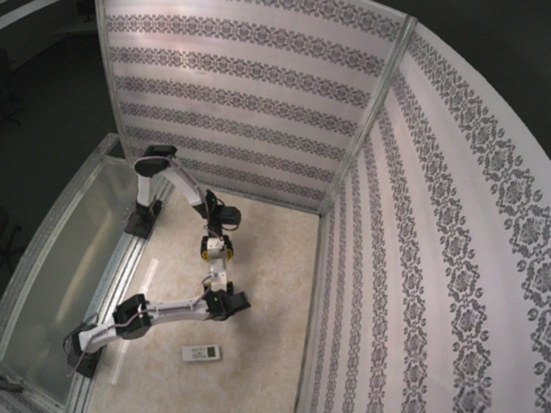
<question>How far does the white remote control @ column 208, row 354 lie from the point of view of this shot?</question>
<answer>Looks like 818 mm.</answer>
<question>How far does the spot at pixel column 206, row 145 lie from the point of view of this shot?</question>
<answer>Looks like 1153 mm.</answer>
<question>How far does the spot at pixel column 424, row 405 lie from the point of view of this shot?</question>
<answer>Looks like 287 mm.</answer>
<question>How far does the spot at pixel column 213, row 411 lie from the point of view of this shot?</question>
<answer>Looks like 710 mm.</answer>
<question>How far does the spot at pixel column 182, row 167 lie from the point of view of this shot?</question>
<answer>Looks like 826 mm.</answer>
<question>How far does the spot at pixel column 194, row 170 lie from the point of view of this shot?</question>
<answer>Looks like 1289 mm.</answer>
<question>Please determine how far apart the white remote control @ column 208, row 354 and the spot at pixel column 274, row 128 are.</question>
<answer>Somewhere around 863 mm.</answer>
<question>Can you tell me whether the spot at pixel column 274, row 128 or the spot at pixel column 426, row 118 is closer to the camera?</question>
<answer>Should be the spot at pixel column 426, row 118.</answer>
